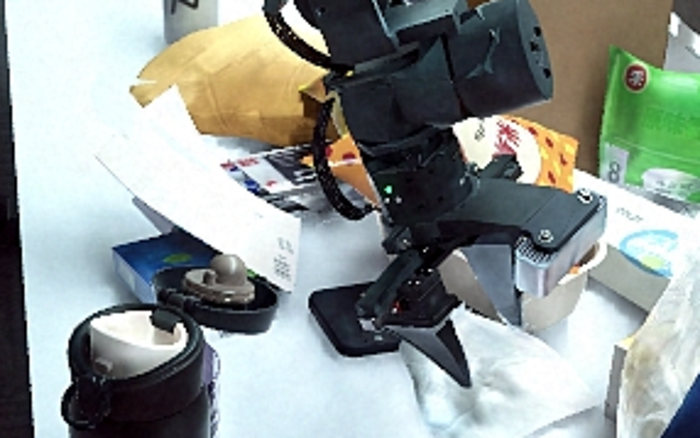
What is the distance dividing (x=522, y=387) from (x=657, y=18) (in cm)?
38.9

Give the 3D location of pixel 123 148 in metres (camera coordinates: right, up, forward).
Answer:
(-0.166, 0.052, 1.065)

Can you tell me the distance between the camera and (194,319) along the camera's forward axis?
0.672 metres

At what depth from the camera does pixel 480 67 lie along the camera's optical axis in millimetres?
783

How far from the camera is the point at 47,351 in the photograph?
1002 millimetres

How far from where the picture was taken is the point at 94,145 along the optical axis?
1.285 m

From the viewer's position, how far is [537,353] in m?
0.992

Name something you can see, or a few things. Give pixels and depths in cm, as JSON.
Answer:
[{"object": "flat sheet", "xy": [204, 194], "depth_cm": 110.1}, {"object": "green package", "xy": [666, 148], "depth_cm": 118.5}]

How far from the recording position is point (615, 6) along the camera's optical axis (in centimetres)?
116.8

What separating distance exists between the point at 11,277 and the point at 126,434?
6.348ft

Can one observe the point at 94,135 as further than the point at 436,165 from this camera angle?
Yes

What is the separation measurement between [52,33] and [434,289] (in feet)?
2.632

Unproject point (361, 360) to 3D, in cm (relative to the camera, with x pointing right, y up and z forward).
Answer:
(0.8, -9.9, 100.6)

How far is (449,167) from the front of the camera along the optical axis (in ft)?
2.730

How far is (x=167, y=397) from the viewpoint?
0.634m

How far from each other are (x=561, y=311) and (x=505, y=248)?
148 mm
